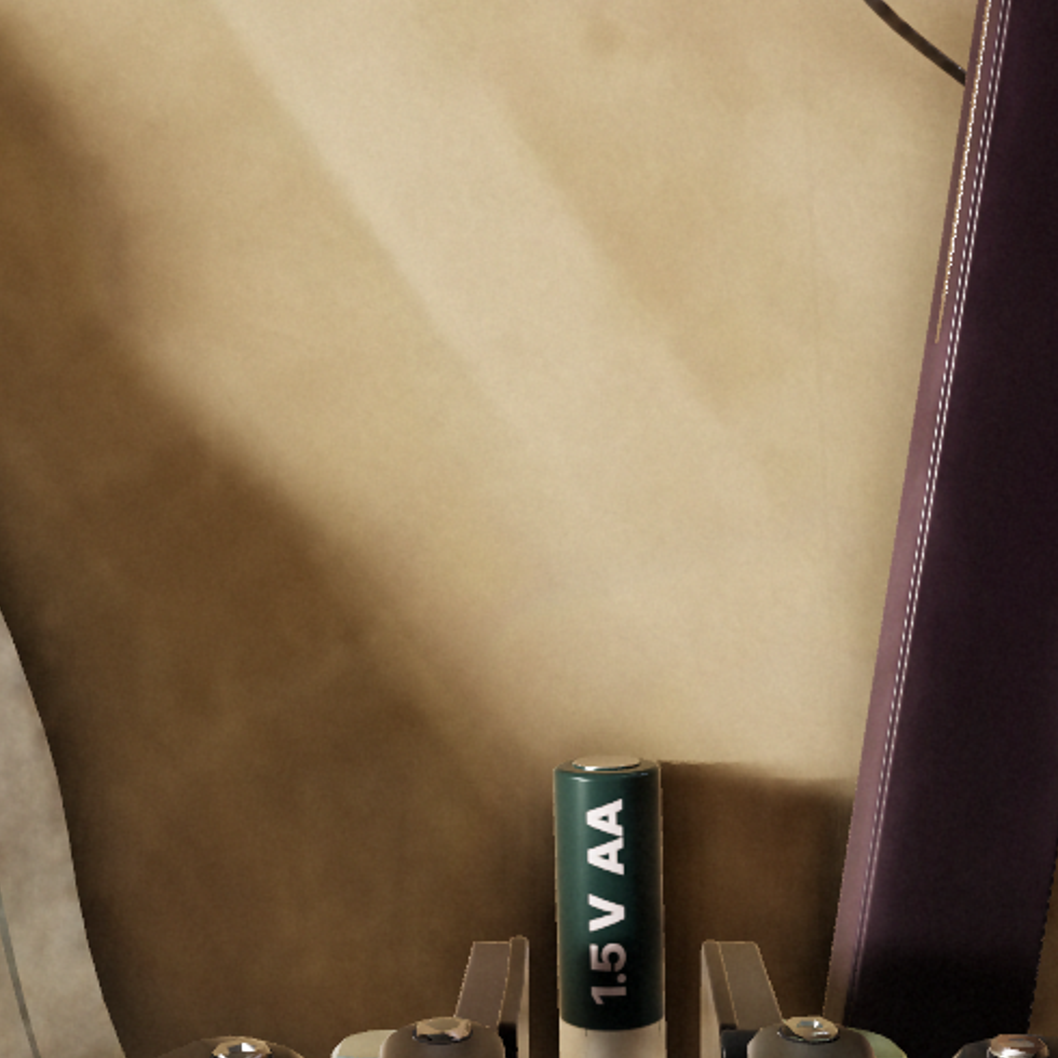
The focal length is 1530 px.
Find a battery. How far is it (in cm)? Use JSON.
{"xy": [618, 1031], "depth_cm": 19.8}
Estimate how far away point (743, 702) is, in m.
0.213
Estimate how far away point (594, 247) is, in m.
0.204
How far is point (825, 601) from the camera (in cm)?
21.4
